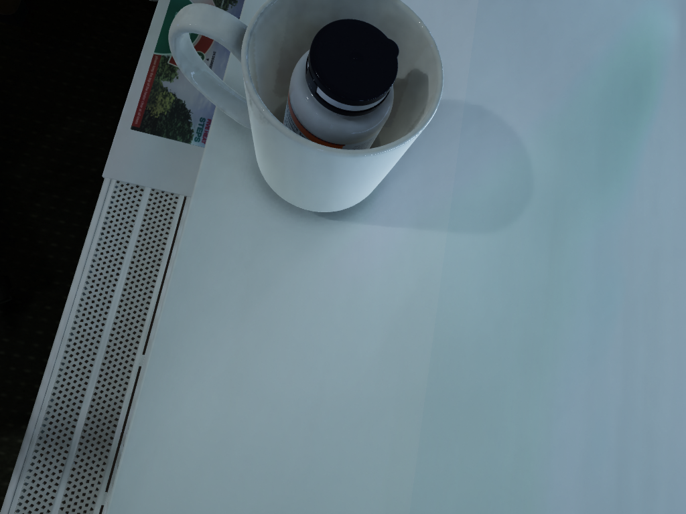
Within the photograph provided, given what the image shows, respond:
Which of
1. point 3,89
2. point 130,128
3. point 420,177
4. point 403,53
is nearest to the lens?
point 403,53

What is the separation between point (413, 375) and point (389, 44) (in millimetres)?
187

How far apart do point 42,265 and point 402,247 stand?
931mm

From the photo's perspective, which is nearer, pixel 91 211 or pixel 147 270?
pixel 147 270

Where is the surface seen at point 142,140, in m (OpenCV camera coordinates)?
(-0.189, -0.110, 0.461)

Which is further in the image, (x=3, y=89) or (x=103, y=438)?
(x=3, y=89)

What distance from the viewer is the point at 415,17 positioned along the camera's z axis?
0.231 metres

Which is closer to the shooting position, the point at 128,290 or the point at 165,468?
the point at 165,468

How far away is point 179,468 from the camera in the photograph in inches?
10.39

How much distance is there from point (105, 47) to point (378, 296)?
108.9cm

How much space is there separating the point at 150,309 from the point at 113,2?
1000 millimetres

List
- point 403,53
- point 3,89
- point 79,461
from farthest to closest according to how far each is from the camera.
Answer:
point 3,89, point 79,461, point 403,53

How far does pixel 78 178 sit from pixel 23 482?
788 millimetres

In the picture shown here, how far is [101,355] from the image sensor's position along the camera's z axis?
42.0 centimetres

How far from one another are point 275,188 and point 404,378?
0.138m

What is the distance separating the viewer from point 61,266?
99.2 cm

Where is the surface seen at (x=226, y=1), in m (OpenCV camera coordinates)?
(-0.120, -0.265, 0.507)

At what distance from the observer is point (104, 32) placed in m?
1.105

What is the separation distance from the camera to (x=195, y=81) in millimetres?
257

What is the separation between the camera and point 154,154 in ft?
1.512

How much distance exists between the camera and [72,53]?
108.2 centimetres

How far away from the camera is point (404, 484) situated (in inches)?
11.22

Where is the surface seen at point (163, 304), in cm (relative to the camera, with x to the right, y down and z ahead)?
(-10.3, 2.7, 27.9)
